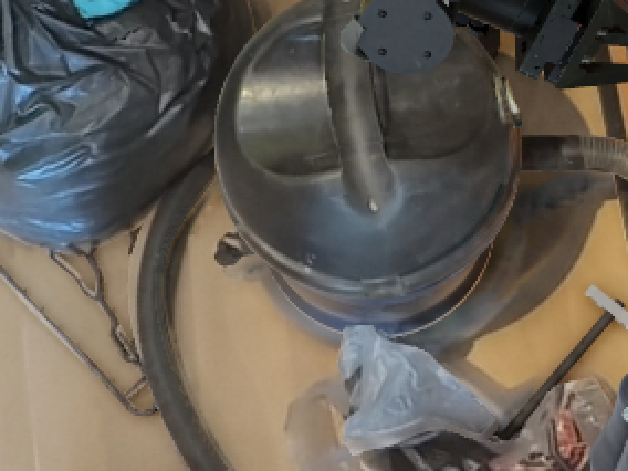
### I want to know how far the spot at pixel (105, 403) is from the camera. Give it in m.
I'd say 2.14 m.

### The spot at pixel (509, 463) is how far from the camera? Give it in m.
Looks like 2.06 m.

### Tell me the distance from the viewpoint to the spot at pixel (430, 149). Give it in m.
1.69 m from the camera.

### In the actual world, the spot at pixel (231, 390) is how far from the spot at pixel (509, 463)? Give it in m.
The distance is about 0.33 m.

### Nearer to camera: the spot at pixel (195, 399), or the spot at pixel (392, 182)?
It's the spot at pixel (392, 182).

